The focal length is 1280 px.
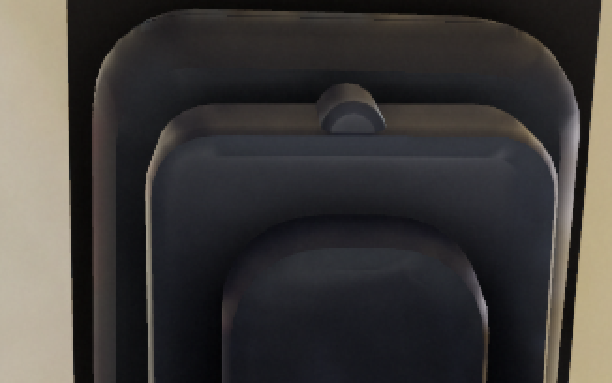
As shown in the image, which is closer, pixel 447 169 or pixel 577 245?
pixel 447 169

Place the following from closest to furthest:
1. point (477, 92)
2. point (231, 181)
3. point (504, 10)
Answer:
point (231, 181) < point (477, 92) < point (504, 10)

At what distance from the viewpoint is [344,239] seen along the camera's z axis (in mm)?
142

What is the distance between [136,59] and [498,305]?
0.202 feet

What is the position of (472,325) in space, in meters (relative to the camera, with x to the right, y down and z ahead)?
(0.019, 0.015, 0.144)

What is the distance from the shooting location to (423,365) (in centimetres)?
14.4

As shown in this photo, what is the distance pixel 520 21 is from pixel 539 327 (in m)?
0.072

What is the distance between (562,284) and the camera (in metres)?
0.190

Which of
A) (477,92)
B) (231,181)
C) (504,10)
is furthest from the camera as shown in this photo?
(504,10)

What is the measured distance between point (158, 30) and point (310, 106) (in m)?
0.032

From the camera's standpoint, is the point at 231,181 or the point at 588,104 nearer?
the point at 231,181

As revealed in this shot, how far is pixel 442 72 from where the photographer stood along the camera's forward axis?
176mm

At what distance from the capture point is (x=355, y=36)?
7.09 inches

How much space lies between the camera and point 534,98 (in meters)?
0.177

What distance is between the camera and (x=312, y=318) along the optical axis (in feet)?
0.467

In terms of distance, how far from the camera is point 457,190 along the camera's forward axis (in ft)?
0.491

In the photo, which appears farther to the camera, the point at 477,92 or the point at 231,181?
the point at 477,92

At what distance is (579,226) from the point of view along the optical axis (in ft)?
0.727

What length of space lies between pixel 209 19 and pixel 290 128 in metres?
0.042

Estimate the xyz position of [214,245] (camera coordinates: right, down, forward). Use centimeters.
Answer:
(-1.1, 0.6, 15.0)

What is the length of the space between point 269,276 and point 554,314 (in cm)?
6.3

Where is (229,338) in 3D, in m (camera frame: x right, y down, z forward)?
(-0.009, 0.017, 0.144)
